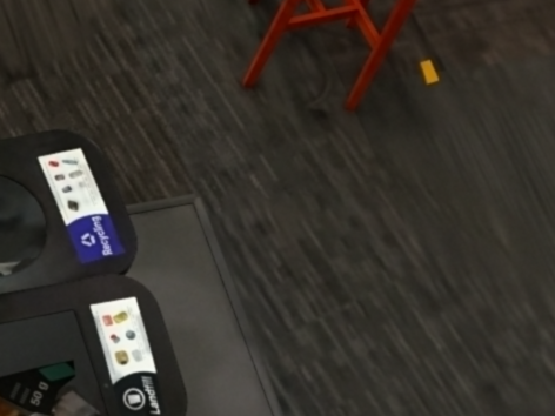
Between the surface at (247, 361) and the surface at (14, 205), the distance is 2 ft.
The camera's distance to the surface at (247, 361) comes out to 8 ft.
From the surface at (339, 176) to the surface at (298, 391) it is 2 ft.
